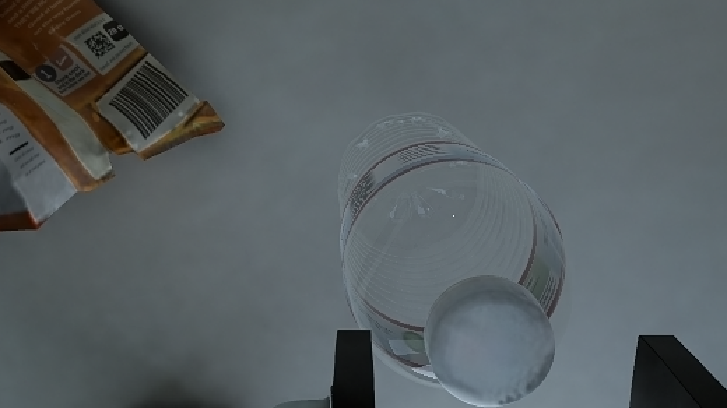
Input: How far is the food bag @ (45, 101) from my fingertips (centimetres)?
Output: Around 21.1 cm to the food bag @ (45, 101).
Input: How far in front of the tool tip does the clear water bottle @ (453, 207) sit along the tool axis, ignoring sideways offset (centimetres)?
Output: I'd say 4.0 cm.
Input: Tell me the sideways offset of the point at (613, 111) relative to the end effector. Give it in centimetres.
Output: Estimate: 8.5 cm right.
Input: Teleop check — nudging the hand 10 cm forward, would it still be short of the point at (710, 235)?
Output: Yes.
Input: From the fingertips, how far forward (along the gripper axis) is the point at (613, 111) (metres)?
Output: Still 0.205 m.
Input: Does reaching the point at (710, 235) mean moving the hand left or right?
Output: Right, I think.
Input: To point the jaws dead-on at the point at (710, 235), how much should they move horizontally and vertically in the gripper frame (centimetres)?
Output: Shift 13.5 cm right and 3.0 cm down.
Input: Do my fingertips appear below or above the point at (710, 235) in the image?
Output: The fingertips appear below the point at (710, 235) in the image.
